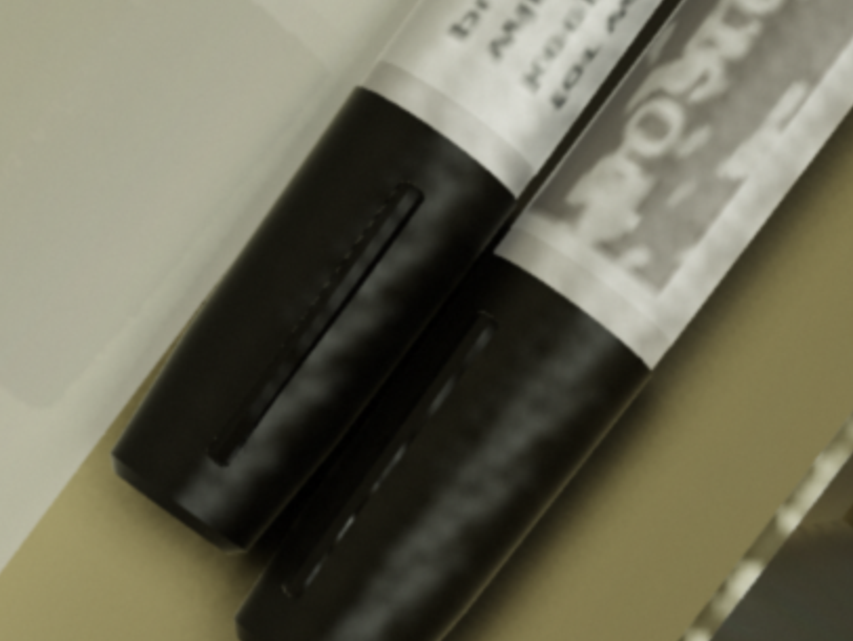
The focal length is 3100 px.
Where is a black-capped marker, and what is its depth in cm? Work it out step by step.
Pixel: (629, 232)
Edges: (655, 34), (815, 155)
Size in pixels = √((815 - 655)² + (155 - 34)²) = 201 px
Actual size ≈ 1.8 cm
Depth = focal length · actual size / size in pixels = 3100 · 1.8 / 201 = 27.8 cm
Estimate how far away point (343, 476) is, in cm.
27.4
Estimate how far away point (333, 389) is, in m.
0.27
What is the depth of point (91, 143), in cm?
23.1
